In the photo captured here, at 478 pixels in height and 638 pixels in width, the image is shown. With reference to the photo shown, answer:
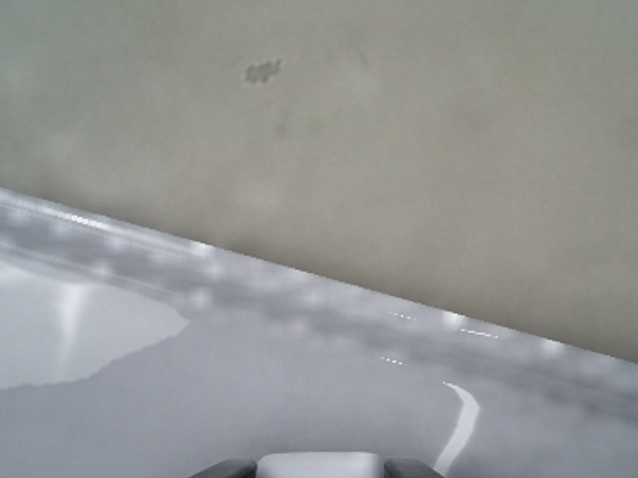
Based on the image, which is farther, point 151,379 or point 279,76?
point 279,76

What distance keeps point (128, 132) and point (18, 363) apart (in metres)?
0.074

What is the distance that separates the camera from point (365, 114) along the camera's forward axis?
0.445 feet

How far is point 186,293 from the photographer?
0.368 feet

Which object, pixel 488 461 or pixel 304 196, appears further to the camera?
pixel 304 196

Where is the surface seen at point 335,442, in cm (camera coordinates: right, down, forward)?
(0.4, 4.9, 9.7)

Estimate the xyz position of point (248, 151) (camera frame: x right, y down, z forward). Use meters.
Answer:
(-0.022, -0.028, 0.133)

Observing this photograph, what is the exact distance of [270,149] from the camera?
0.133m

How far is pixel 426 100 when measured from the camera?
0.136 metres

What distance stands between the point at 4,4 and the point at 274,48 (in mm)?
102

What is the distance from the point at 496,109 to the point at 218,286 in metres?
0.104

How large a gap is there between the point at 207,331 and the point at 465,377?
6.7cm

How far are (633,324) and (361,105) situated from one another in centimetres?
10.3

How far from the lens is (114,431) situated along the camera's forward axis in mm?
102

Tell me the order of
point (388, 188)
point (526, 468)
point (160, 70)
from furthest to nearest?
1. point (160, 70)
2. point (388, 188)
3. point (526, 468)

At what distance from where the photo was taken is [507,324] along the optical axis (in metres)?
0.108

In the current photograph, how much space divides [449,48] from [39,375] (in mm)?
159

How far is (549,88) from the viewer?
0.135m

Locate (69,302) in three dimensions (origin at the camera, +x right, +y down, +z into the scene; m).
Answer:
(-0.067, 0.017, 0.115)

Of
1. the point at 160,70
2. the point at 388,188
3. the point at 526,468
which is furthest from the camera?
the point at 160,70

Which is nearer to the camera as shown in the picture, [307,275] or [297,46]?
[307,275]

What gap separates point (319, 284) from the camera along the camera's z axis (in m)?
0.102

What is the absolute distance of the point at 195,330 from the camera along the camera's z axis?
11.0cm
